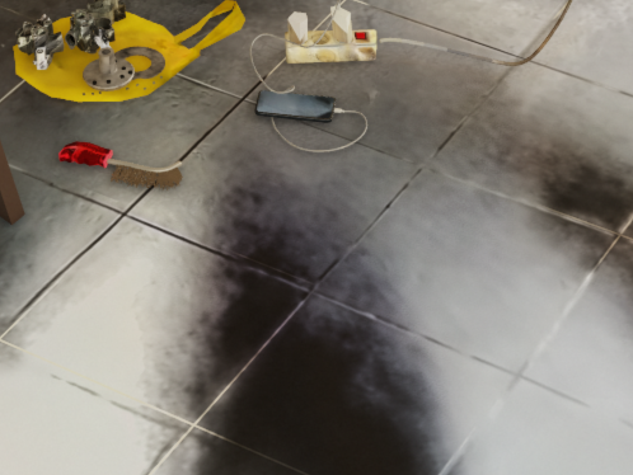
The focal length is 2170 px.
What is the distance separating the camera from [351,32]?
4.534 meters

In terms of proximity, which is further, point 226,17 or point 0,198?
point 226,17

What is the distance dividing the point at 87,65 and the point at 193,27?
267 mm

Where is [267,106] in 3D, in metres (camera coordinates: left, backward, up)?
(0.099, -4.417, 0.267)

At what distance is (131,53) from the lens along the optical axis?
456.3 cm

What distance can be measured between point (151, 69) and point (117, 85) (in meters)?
0.098

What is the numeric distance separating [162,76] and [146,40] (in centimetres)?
13.8

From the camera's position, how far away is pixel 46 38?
177.63 inches

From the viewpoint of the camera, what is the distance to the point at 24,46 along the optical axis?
4.544 metres

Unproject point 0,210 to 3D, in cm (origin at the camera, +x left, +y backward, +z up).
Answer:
(60.4, -415.3, 5.2)

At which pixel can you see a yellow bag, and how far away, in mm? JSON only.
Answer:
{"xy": [132, 33], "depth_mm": 4627}

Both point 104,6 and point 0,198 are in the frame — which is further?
point 104,6

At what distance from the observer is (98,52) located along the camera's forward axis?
445.9 cm

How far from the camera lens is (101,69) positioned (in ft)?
14.689

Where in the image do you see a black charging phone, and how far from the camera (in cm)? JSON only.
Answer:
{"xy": [291, 107], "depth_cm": 441.6}

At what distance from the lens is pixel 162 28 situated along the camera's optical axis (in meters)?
4.643

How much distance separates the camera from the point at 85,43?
4.554 metres

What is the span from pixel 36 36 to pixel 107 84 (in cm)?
18.6
